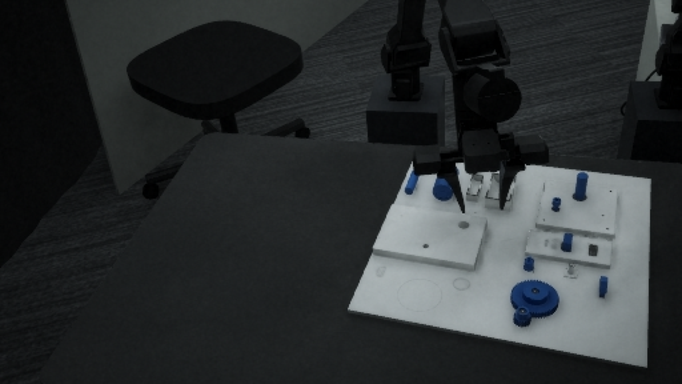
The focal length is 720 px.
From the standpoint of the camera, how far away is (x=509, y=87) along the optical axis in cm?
89.1

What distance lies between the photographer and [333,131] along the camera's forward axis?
2.711m

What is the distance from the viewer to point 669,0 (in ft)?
7.070

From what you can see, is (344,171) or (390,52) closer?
(344,171)

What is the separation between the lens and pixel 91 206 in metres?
2.484

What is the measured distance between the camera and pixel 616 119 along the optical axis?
102.33 inches

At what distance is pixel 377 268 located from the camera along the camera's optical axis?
104.3 cm

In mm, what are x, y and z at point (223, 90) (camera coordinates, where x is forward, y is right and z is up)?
(2061, -339, 293)

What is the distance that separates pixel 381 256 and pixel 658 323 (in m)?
0.383

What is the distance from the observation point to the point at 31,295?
2.159m

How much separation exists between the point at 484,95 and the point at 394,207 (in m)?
0.293

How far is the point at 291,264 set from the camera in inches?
42.34

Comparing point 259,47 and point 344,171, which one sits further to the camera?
point 259,47

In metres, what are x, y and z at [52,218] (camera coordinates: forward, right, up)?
(2.451, -0.986, -0.089)

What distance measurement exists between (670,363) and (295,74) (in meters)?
1.525

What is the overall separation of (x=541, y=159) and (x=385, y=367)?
0.352 metres

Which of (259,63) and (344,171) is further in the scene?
(259,63)
